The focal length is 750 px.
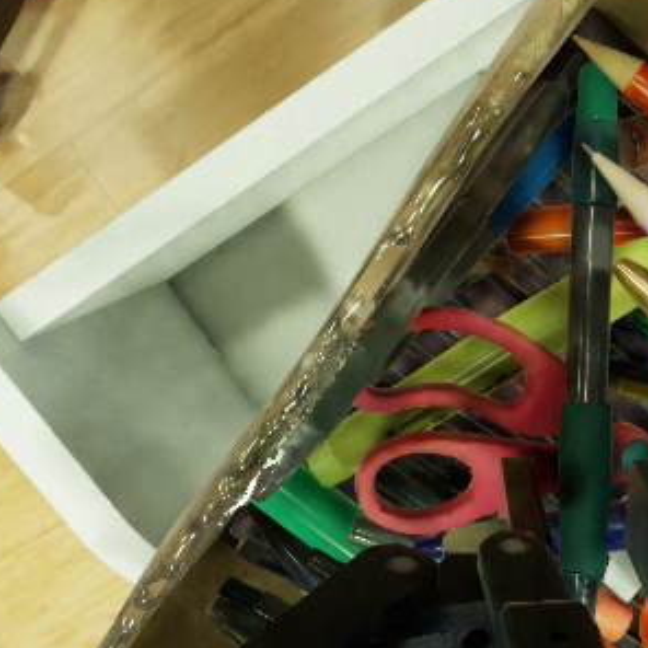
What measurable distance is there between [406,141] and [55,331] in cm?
15.4

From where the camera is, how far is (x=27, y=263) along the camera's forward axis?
2.380ft

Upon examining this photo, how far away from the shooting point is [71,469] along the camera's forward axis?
22.0cm

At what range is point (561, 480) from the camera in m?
0.159

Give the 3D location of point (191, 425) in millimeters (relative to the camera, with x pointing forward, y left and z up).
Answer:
(288, 48, -40)

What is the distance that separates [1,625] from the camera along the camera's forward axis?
2.693 ft

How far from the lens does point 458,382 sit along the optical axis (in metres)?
0.177

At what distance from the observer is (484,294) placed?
20.7 centimetres

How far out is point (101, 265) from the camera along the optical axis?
0.222 meters

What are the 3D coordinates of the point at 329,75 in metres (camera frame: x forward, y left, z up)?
(0.202, -0.003, 0.061)

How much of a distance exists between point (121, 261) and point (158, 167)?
485 mm

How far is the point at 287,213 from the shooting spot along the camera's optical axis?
32.8 cm

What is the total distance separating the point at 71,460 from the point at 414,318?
4.48 inches
